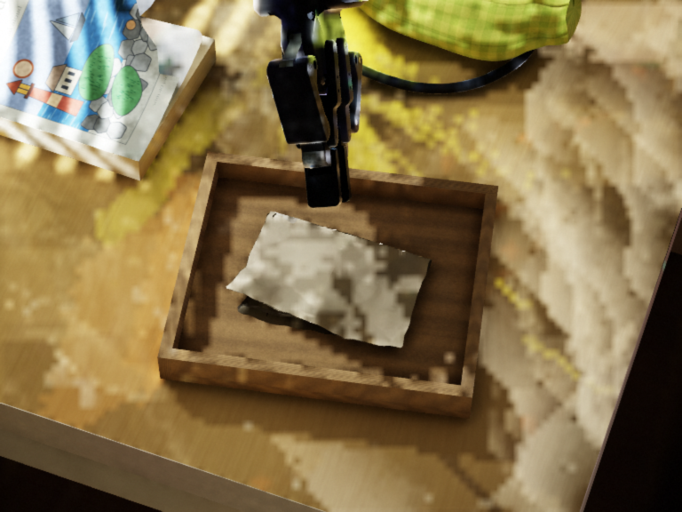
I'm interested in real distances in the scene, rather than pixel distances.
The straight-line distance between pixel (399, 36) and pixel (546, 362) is 0.30 meters.
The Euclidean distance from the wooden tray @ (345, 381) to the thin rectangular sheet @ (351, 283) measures 0.08 meters.
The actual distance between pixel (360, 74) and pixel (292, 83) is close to 0.12 meters.
